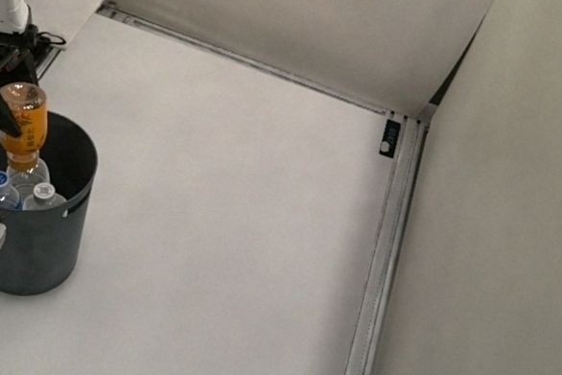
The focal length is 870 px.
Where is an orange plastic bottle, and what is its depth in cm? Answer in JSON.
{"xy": [29, 99], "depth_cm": 116.4}
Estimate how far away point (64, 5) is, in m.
1.807
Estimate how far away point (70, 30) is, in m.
1.763
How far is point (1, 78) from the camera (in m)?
1.198
